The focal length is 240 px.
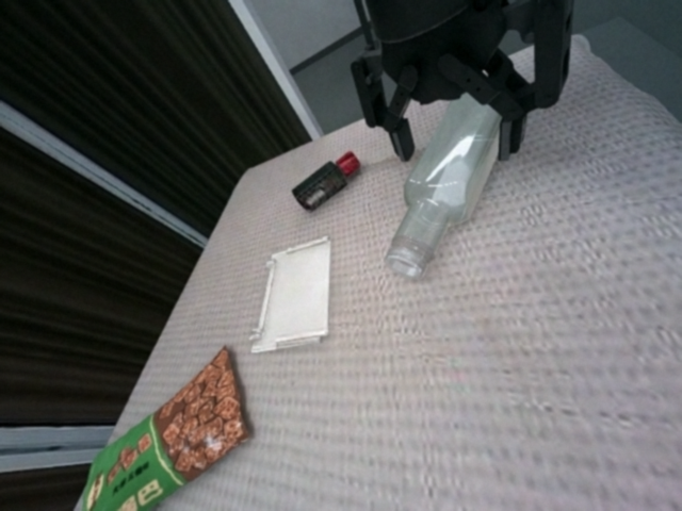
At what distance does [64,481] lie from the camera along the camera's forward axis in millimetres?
415

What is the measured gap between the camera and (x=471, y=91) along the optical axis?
6.43 inches

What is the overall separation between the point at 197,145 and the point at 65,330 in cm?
46.8

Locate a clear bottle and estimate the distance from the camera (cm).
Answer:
(467,124), 22.3 cm

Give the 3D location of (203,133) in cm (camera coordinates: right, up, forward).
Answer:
(-34.3, 30.3, 58.9)

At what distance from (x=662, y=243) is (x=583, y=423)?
135 millimetres

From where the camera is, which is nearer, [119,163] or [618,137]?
[618,137]

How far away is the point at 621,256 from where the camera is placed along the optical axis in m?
0.169

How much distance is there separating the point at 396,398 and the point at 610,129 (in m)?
0.312

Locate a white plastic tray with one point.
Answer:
(307, 266)

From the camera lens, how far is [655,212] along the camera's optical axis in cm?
17.3

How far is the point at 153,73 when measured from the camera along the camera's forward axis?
495 millimetres

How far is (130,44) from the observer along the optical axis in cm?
45.9

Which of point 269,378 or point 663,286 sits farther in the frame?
point 269,378

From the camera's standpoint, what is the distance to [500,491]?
0.451ft

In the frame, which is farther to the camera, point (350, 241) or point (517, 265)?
point (350, 241)

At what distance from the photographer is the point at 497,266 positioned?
0.665 ft

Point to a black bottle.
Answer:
[334,179]

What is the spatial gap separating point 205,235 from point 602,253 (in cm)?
79.5

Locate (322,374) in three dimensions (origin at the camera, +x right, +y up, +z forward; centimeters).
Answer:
(-1.7, -11.1, 22.2)
